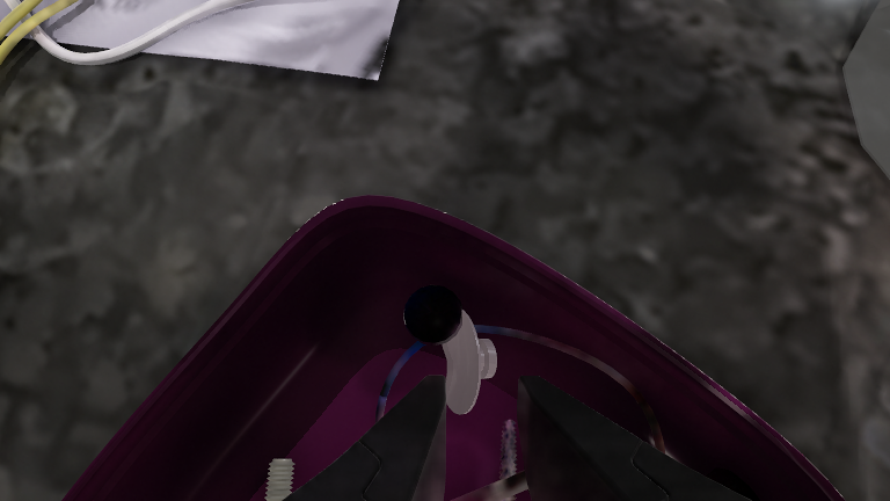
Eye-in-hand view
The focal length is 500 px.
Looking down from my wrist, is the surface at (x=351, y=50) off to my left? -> Yes
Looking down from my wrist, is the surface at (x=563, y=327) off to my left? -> No
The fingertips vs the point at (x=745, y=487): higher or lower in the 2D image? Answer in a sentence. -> The fingertips are higher in the 2D image.
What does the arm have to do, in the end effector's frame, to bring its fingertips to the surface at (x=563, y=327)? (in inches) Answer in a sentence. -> It's 0.7 in right, 0.5 in up and 0.3 in forward in the gripper's frame.
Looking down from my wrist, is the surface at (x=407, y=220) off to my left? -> Yes
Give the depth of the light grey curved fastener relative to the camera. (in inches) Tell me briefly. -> 4.6 in or so.
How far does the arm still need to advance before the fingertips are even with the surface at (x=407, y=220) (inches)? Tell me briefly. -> 0.3 in ahead.
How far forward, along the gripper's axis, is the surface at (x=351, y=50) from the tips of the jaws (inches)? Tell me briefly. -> Roughly 2.2 in.
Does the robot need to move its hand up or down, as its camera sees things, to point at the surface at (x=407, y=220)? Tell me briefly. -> Up in the wrist-cam view.
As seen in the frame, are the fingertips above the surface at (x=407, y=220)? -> No.
